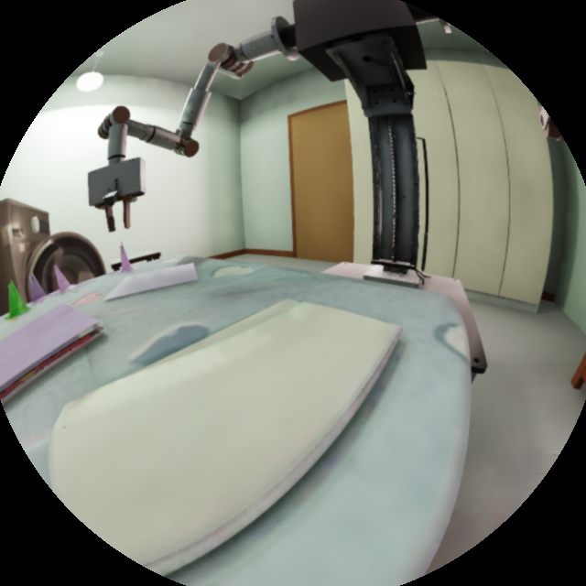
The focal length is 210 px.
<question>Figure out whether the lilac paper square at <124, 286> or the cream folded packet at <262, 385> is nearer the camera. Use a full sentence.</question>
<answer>When the cream folded packet at <262, 385> and the lilac paper square at <124, 286> are compared by distance to the camera, the closer is the cream folded packet.</answer>
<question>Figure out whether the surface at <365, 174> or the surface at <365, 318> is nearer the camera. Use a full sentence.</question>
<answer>When the surface at <365, 318> and the surface at <365, 174> are compared by distance to the camera, the closer is the surface at <365, 318>.</answer>
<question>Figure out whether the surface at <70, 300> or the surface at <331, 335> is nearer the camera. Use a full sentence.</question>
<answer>When the surface at <331, 335> and the surface at <70, 300> are compared by distance to the camera, the closer is the surface at <331, 335>.</answer>
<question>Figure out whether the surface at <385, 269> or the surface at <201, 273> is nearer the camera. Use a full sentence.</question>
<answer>When the surface at <201, 273> and the surface at <385, 269> are compared by distance to the camera, the closer is the surface at <201, 273>.</answer>
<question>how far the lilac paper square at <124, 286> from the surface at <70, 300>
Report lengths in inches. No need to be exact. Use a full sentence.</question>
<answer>The straight-line distance between the lilac paper square at <124, 286> and the surface at <70, 300> is 5 inches.</answer>
